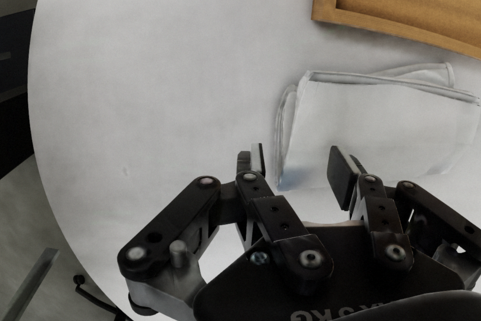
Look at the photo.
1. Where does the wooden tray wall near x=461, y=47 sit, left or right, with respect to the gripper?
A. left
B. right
B. right
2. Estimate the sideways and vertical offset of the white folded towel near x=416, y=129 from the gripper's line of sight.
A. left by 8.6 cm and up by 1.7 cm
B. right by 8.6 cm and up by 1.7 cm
B. right by 8.6 cm and up by 1.7 cm
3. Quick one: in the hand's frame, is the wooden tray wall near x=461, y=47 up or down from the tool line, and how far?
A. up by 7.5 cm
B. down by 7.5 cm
A. up by 7.5 cm
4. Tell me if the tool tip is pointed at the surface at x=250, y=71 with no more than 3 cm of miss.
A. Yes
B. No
B. No
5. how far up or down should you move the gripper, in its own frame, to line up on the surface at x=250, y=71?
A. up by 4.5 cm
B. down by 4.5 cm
A. up by 4.5 cm
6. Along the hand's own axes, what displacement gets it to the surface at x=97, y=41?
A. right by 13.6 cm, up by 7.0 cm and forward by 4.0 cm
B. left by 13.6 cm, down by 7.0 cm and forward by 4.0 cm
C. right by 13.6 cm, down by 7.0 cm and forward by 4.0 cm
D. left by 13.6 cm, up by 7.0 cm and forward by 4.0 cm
D. left by 13.6 cm, up by 7.0 cm and forward by 4.0 cm
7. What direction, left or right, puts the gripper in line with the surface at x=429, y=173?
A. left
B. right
B. right
